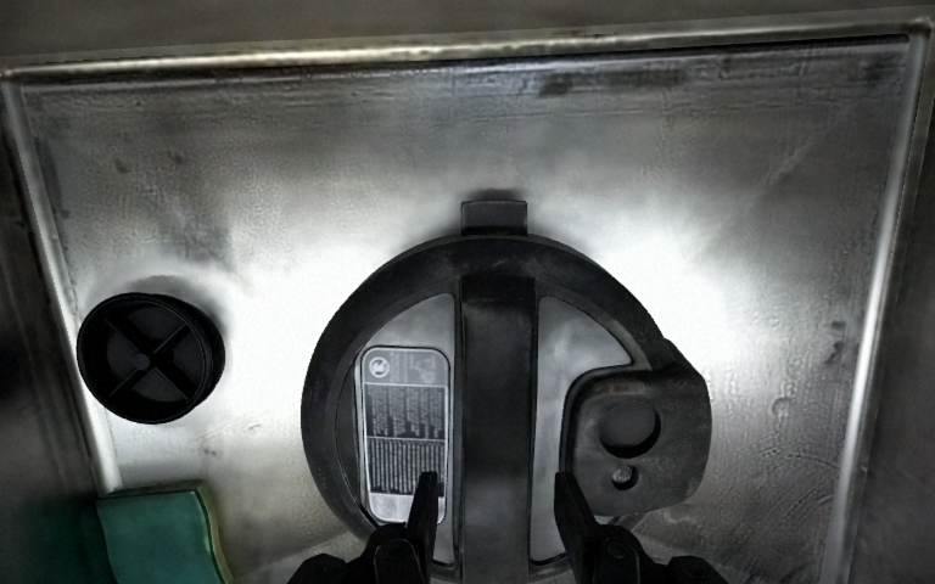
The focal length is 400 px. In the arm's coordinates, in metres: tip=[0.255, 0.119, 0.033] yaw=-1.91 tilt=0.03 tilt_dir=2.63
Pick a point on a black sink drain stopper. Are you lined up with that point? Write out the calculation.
Black sink drain stopper: at (151, 376)
Going straight down, the gripper lands at: (494, 469)
Error right in the picture ~ -0.215 m
Error up in the picture ~ 0.008 m
Picture right, in the arm's axes = (cos(yaw), sin(yaw)) = (cos(-1.91), sin(-1.91)) = (-0.333, -0.943)
Picture up, in the arm's axes = (-sin(yaw), cos(yaw)) = (0.943, -0.333)
Move = error right * picture right + error up * picture up = -0.215 * (-0.333, -0.943) + 0.008 * (0.943, -0.333) = (0.079, 0.200) m
Goal = tip + move = (0.255, 0.119) + (0.079, 0.200) = (0.334, 0.319) m
Length of the move = sqrt(0.079**2 + 0.200**2) = 0.215 m
Lined up (within 0.02 m)? 0.215 >= 0.02, so no
